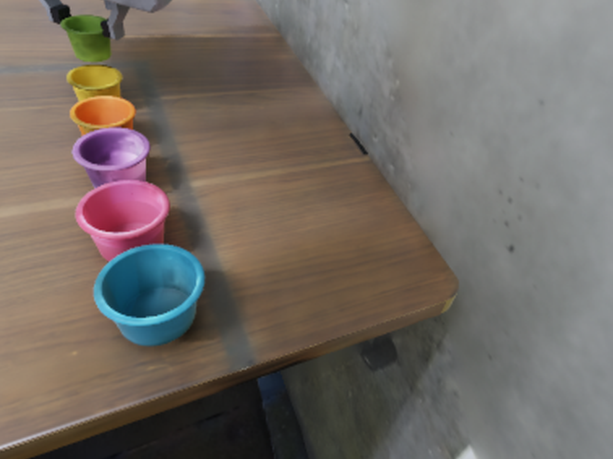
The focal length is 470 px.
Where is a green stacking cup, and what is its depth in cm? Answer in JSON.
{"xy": [81, 44], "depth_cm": 52.1}
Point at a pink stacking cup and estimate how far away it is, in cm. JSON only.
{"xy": [117, 223], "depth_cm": 43.4}
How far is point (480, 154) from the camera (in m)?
0.412
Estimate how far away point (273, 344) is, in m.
0.382
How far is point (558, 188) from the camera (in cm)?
34.4
